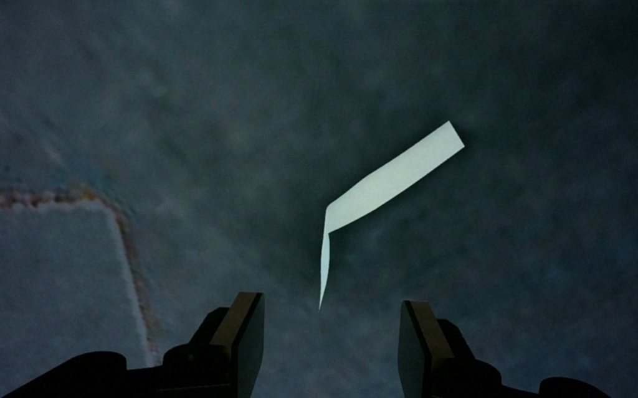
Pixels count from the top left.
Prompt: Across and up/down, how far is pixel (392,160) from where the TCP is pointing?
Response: 1.9 centimeters right, 4.6 centimeters up

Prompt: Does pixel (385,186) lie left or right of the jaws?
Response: right

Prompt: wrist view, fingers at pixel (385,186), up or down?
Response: up

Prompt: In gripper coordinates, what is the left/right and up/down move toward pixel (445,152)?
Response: 3.2 centimeters right, 5.1 centimeters up

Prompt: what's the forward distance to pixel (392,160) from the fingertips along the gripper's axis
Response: 2.7 centimeters

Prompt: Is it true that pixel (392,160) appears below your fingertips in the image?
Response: no

